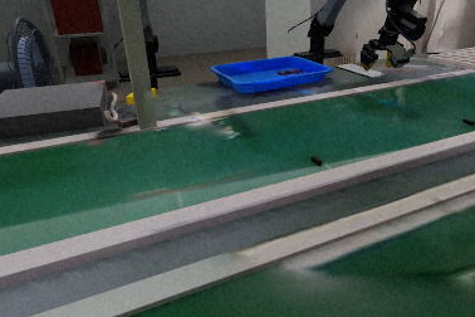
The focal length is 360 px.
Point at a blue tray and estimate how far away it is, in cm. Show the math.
Pixel: (255, 71)
Opposite edges: (219, 80), (330, 66)
Size in the image = sqrt((330 - 219)**2 + (80 - 66)**2) = 112 px
True size ~ 38.0 cm
Depth = focal length * true size / size in the image = 360 * 38.0 / 112 = 122.1 cm
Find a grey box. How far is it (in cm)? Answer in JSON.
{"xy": [72, 111], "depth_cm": 84.5}
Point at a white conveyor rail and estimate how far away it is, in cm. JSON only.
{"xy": [6, 151], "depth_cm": 75.6}
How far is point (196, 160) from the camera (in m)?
0.721
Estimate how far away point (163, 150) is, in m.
0.765
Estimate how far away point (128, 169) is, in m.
0.692
